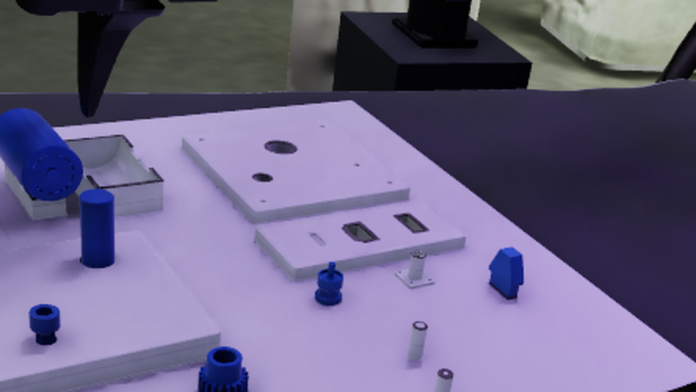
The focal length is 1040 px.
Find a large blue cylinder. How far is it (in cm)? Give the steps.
Pixel: (32, 148)
Edges: (14, 173), (58, 135)
Size in pixels = sqrt((58 - 14)**2 + (173 - 135)**2) = 58 px
True size ~ 3.2 cm
Depth = focal length * true size / size in pixels = 1040 * 3.2 / 58 = 57.4 cm
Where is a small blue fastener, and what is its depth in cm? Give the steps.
Pixel: (41, 322)
Edges: (44, 304), (44, 344)
Size in pixels = 344 - 304 = 40 px
True size ~ 1.8 cm
Depth = focal length * true size / size in pixels = 1040 * 1.8 / 40 = 46.8 cm
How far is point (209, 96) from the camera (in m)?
0.789
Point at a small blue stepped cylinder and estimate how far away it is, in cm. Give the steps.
Pixel: (326, 292)
Edges: (327, 305), (331, 262)
Size in pixels = sqrt((331 - 327)**2 + (305 - 262)**2) = 43 px
True size ~ 2.4 cm
Depth = focal length * true size / size in pixels = 1040 * 2.4 / 43 = 58.0 cm
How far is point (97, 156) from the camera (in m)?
0.634
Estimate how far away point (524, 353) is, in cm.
54.2
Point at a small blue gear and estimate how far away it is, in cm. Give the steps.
Pixel: (213, 381)
Edges: (199, 377), (249, 377)
Size in pixels = 249 - 199 = 50 px
True size ~ 2.2 cm
Depth = focal length * true size / size in pixels = 1040 * 2.2 / 50 = 45.8 cm
